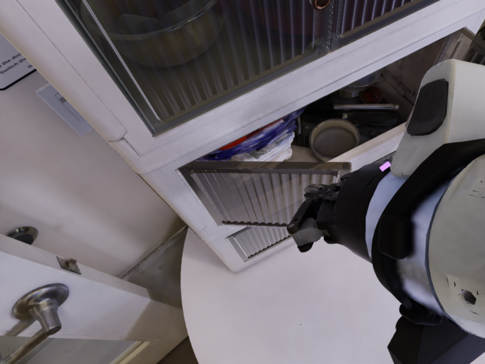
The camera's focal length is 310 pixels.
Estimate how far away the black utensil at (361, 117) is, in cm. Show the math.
True size: about 18.0 cm
Opposite edges: (301, 116), (396, 119)
Size in the image = sqrt((396 - 301)^2 + (119 - 116)^2) = 95 px
Depth = focal length * true size / size in the image = 310 * 18.0 / 95 = 58.7 cm
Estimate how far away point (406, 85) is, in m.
0.581
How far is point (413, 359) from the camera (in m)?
0.187
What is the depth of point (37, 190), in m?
0.608
